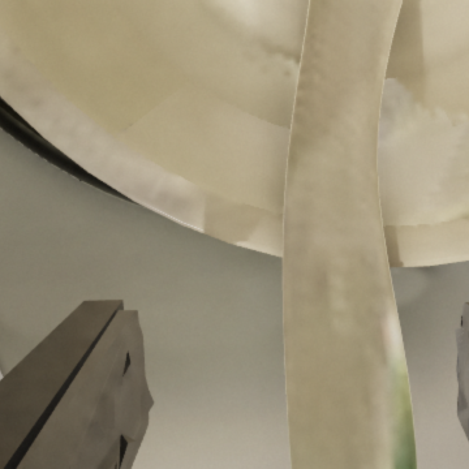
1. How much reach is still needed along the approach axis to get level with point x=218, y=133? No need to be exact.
~5 cm
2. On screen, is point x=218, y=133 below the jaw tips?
No
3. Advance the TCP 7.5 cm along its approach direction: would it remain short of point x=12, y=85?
No
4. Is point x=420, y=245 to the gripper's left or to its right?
Right
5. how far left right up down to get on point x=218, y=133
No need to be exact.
Left 2 cm and up 2 cm
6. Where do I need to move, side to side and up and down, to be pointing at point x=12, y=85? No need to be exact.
Left 4 cm and up 3 cm
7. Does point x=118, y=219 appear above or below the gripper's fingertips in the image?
Above
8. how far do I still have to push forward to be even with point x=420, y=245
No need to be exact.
~3 cm
